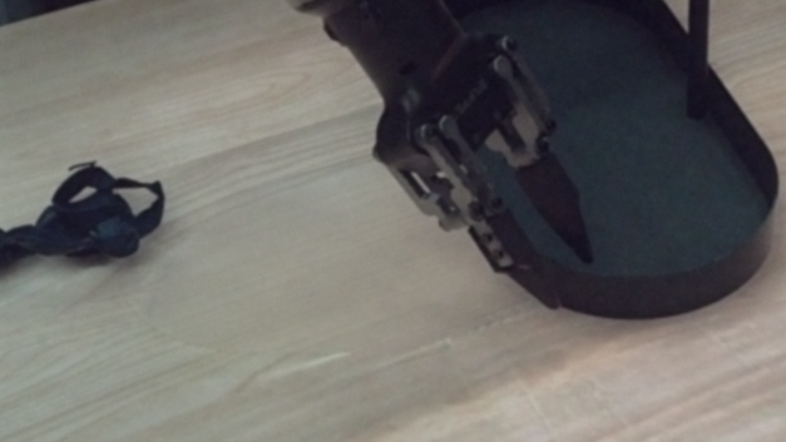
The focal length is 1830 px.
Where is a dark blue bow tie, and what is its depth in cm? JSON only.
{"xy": [97, 219], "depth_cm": 95.6}
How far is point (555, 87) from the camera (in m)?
1.067
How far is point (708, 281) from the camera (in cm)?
92.5
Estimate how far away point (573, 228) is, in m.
0.920
